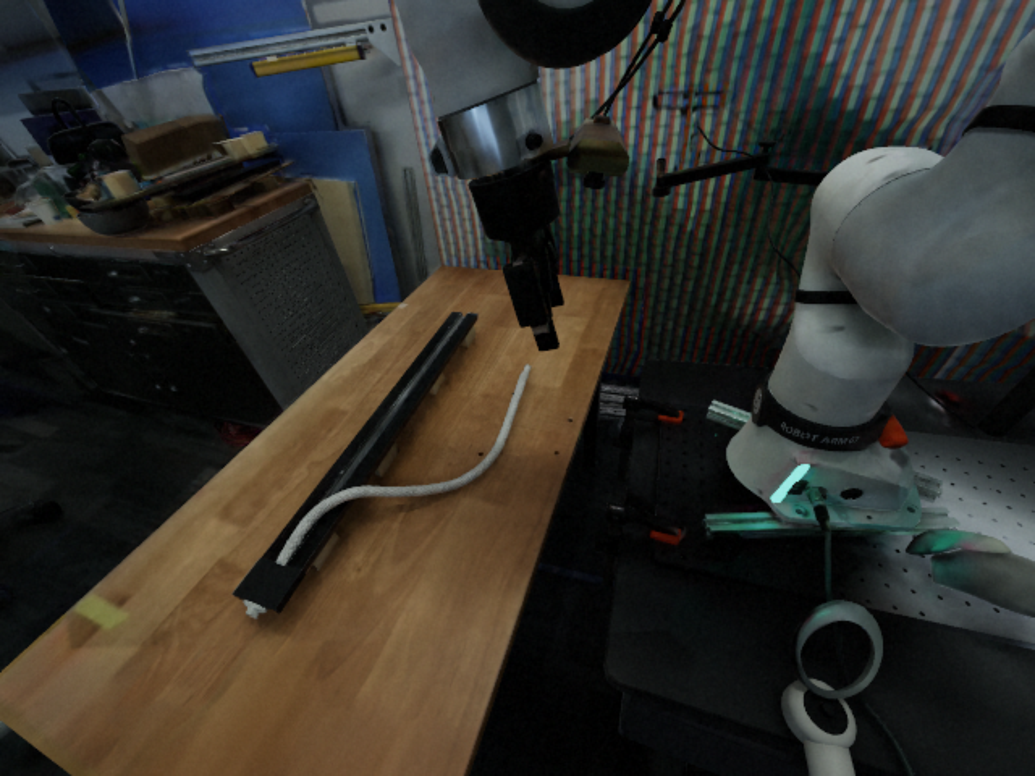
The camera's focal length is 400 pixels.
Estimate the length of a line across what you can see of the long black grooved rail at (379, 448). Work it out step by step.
Physical span ≈ 64.8 cm
Edge pixels: (248, 615), (474, 328)
Span in the image = √((474 − 248)² + (615 − 328)²) = 365 px
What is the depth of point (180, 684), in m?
0.482
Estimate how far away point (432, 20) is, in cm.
26.6
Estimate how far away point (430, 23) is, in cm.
26.8
